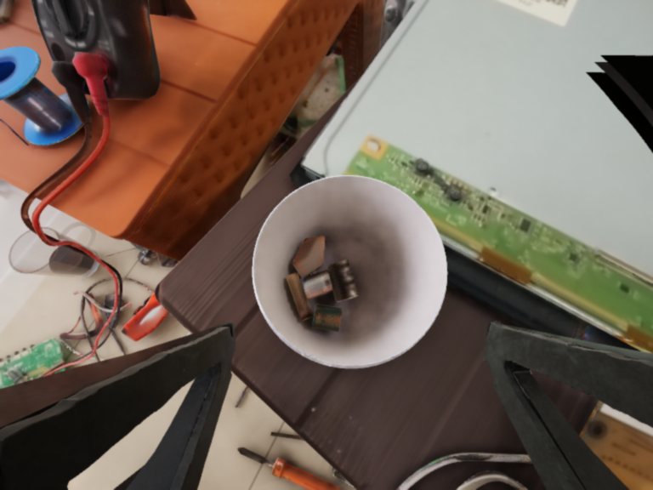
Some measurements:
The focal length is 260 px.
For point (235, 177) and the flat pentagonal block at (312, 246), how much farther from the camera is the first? 10.1 cm.
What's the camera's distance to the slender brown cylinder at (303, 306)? 14.0 cm.
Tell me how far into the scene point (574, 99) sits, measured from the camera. 17.9 cm.
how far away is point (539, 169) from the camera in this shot 16.4 cm.
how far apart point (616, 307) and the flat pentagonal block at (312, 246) 16.6 cm.
